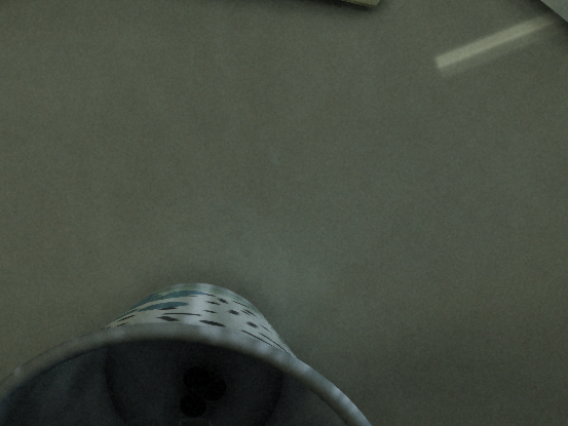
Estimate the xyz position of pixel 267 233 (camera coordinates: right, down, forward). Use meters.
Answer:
(-0.006, 0.007, 0.230)

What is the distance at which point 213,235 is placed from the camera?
228 millimetres

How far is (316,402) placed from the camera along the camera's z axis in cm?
17.6

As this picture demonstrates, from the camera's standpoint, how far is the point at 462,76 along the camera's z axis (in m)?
0.228

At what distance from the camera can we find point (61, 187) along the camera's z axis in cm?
22.1

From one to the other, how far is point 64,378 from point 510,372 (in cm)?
15.5

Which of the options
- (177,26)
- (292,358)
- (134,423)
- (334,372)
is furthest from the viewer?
(334,372)

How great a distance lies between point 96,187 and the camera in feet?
0.730

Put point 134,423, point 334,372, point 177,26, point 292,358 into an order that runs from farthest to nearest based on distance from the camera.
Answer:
point 334,372
point 177,26
point 134,423
point 292,358

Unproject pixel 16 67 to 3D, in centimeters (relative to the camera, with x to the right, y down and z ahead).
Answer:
(-8.9, -4.9, 21.5)

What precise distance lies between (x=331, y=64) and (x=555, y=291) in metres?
0.108

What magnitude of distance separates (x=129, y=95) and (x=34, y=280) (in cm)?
7.3

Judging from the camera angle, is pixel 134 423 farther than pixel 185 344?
No

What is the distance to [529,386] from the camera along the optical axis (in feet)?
0.803

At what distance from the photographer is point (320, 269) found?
23.3 cm

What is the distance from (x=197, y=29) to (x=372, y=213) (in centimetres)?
8.4

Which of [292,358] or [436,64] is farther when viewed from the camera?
[436,64]

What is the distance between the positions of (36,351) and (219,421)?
7.0 cm

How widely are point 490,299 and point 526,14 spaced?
9.3cm

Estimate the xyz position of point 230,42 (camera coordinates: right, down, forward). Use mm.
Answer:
(-18, -56, 220)

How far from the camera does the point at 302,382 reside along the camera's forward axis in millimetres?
117

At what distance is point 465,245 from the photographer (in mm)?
236
